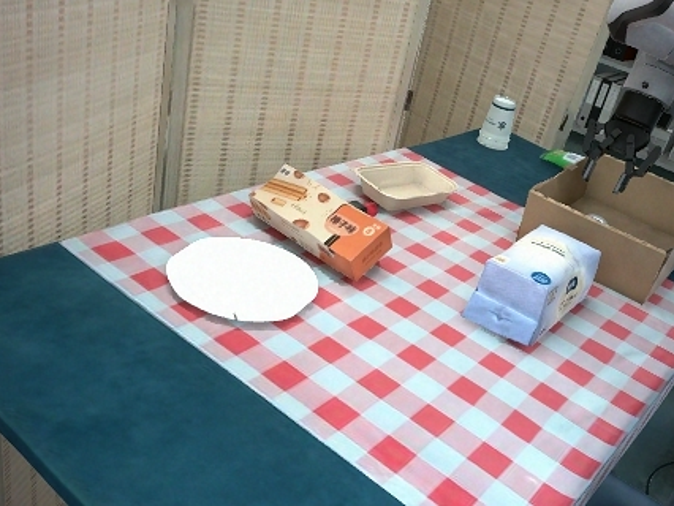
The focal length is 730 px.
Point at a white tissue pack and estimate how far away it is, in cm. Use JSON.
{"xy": [532, 288], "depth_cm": 100.6}
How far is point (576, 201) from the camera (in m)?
1.541
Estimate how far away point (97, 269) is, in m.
0.951
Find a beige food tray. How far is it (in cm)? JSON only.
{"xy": [404, 176], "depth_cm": 140.4}
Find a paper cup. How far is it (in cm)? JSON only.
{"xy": [492, 128], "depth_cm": 170.3}
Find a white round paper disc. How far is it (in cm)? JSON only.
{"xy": [222, 263], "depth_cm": 103.0}
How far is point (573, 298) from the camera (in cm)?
111.1
